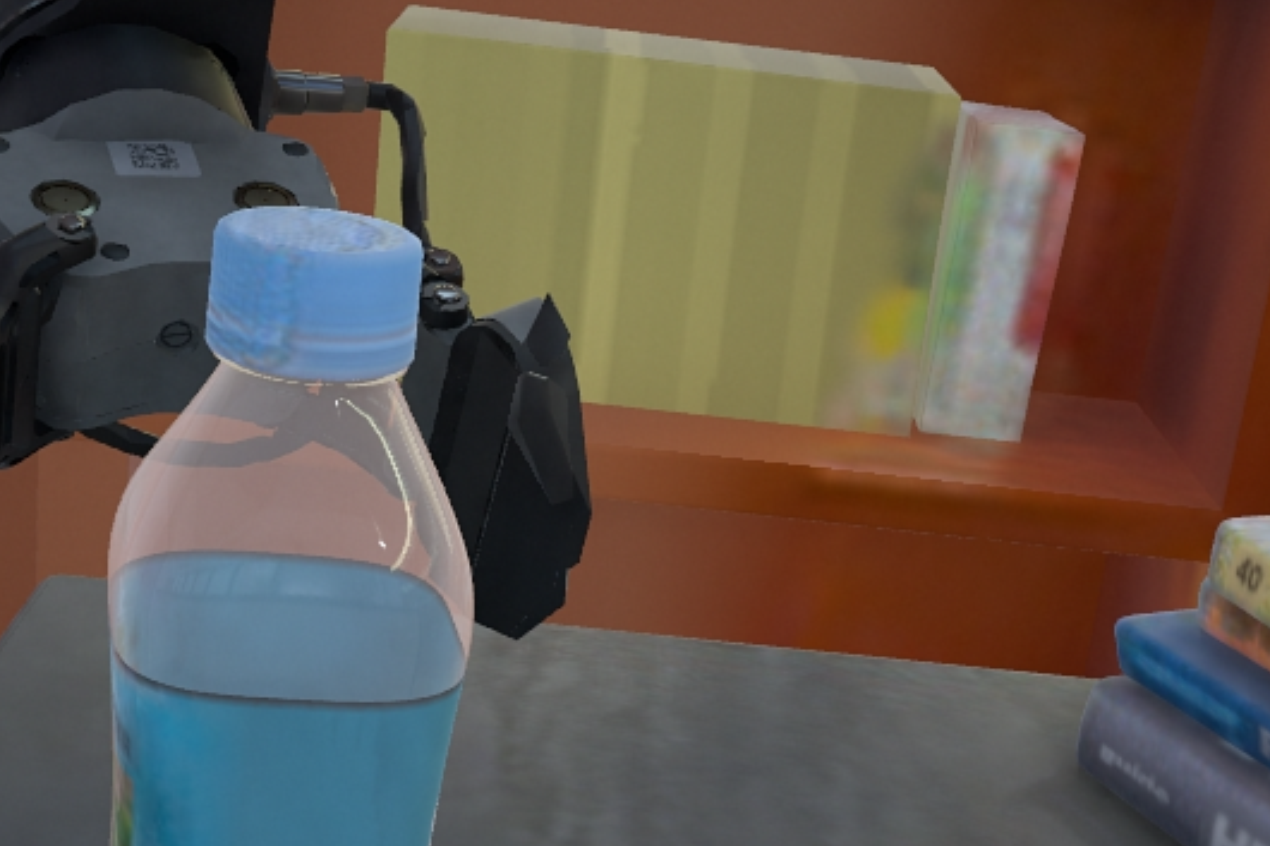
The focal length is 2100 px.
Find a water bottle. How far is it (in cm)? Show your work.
Location: (264, 528)
Edge pixels: (110, 681), (459, 694)
Span in pixels = √((459 − 110)² + (694 − 681)²) = 349 px
True span ≈ 5.3 cm
Distance from the camera = focal length × true span / span in pixels = 2100 × 5.3 / 349 = 31.9 cm
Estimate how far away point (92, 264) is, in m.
0.387
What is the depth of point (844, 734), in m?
0.564
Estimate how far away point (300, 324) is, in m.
0.303
